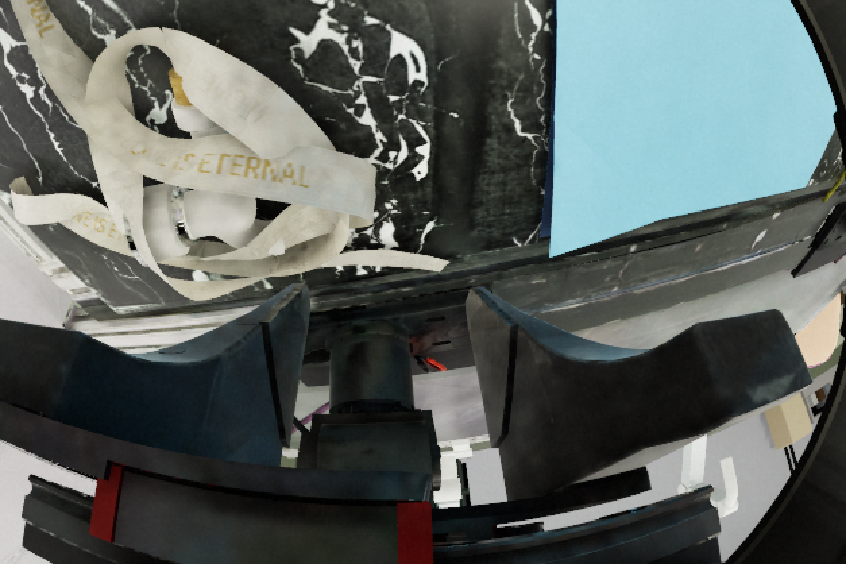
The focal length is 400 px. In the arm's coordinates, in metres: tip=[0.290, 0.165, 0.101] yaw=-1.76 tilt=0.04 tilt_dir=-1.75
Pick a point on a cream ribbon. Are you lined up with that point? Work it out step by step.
Cream ribbon: pixel (286, 142)
Spot straight below the gripper: (379, 159)
Gap right in the picture ≈ -0.036 m
Gap up in the picture ≈ 0.032 m
Picture right, in the arm's axes = (cos(yaw), sin(yaw)) = (cos(-1.76), sin(-1.76)) = (-0.188, -0.982)
Picture up, in the arm's axes = (-sin(yaw), cos(yaw)) = (0.982, -0.188)
Move = gap right × picture right + gap up × picture up = -0.036 × (-0.188, -0.982) + 0.032 × (0.982, -0.188) = (0.038, 0.029) m
Target = tip + move = (0.290, 0.165) + (0.038, 0.029) = (0.328, 0.194) m
Length of the move = √(0.038² + 0.029²) = 0.048 m
Lined up (within 0.02 m)? 0.048 ≥ 0.02, so no
